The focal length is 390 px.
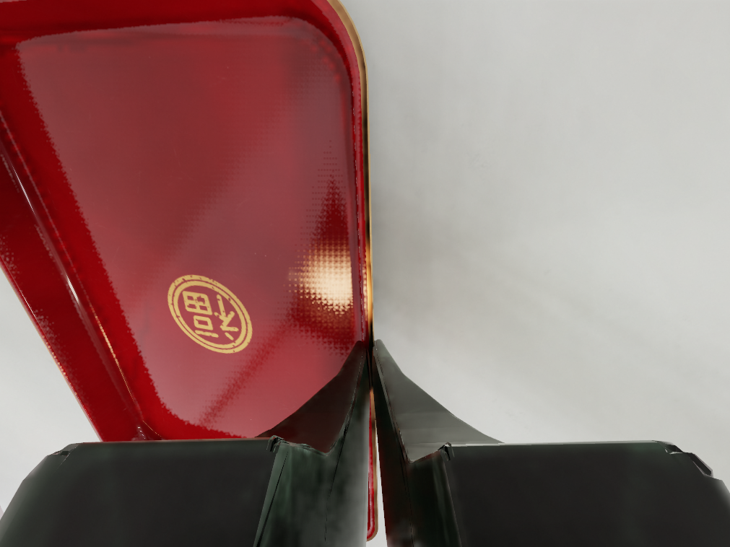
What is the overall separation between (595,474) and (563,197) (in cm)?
13.2

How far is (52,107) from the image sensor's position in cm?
14.4

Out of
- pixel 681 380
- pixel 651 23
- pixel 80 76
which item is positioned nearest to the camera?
pixel 651 23

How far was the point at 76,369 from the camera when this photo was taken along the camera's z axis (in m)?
0.20

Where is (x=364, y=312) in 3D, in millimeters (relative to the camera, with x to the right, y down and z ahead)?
(0, 13, 123)

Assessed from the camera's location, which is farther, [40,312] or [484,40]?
[40,312]

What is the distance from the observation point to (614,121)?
0.408 ft

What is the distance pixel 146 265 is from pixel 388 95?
0.412ft

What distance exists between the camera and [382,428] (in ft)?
0.34

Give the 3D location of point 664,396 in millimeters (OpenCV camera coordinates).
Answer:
(134, 55, 173)

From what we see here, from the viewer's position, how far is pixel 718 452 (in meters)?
0.18

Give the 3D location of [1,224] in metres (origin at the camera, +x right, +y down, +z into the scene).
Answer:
(-0.152, -0.021, 0.162)

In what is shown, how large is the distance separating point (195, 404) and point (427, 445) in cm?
19.4

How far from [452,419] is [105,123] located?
154mm

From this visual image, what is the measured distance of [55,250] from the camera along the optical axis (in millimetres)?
180

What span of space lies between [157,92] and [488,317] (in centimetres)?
15.4

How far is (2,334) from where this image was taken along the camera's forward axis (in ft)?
0.91

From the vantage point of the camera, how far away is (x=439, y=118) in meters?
0.14

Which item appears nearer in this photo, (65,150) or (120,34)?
(120,34)

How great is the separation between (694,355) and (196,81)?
215 mm

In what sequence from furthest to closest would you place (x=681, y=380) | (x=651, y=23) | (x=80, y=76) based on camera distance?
(x=681, y=380) > (x=80, y=76) > (x=651, y=23)

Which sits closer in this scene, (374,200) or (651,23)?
(651,23)

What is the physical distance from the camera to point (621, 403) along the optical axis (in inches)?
7.11
